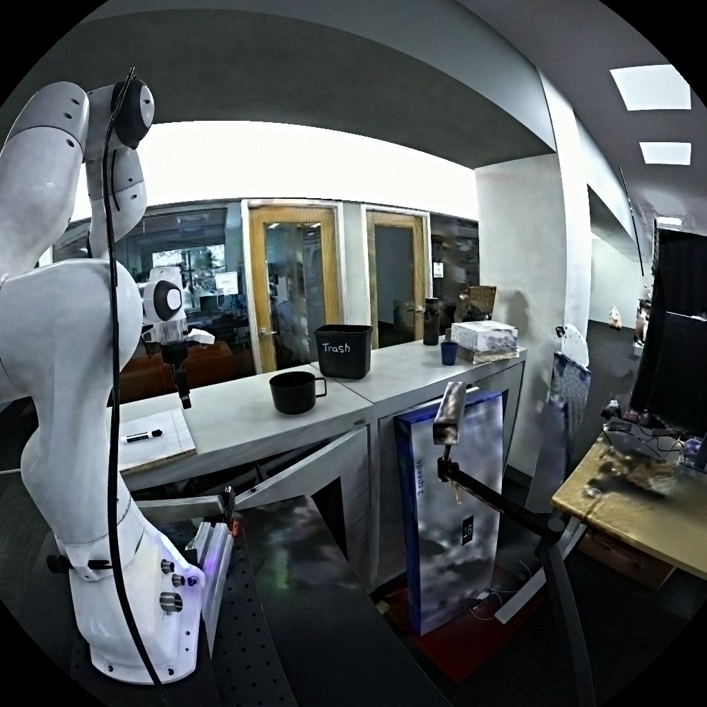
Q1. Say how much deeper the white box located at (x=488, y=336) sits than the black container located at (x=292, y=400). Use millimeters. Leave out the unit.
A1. 343

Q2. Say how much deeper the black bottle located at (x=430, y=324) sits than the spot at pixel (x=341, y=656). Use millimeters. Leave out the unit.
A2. 1135

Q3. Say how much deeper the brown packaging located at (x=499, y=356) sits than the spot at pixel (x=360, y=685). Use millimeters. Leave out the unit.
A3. 880

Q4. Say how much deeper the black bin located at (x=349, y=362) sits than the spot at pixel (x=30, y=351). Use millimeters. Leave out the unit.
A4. 857

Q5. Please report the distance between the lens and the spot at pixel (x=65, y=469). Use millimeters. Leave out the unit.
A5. 149

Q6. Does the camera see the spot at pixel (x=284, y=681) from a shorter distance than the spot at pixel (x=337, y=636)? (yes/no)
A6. Yes

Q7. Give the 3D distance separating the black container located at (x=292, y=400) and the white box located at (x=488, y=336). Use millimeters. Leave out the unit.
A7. 791

